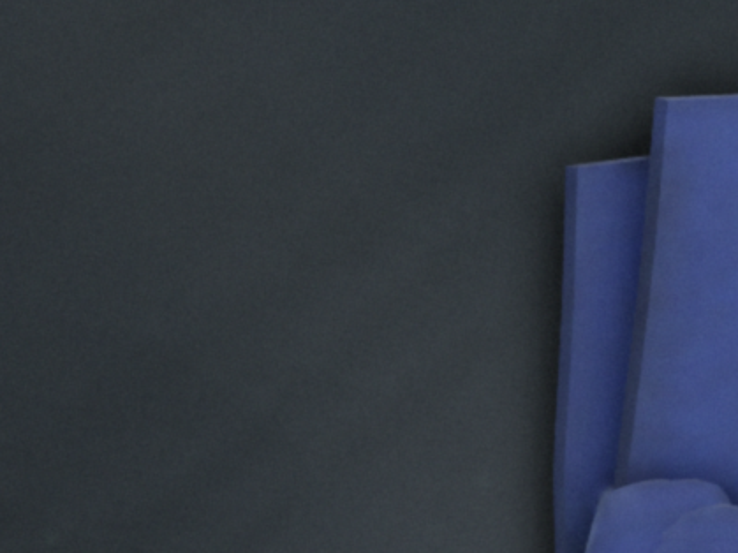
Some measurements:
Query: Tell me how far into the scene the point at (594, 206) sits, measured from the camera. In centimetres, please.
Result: 16.7 cm
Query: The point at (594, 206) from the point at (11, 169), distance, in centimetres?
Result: 5.2 cm
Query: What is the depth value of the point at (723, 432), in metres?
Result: 0.153 m
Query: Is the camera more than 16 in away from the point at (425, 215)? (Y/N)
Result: N
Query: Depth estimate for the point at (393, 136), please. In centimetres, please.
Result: 17.9 cm
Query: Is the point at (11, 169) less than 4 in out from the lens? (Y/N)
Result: N
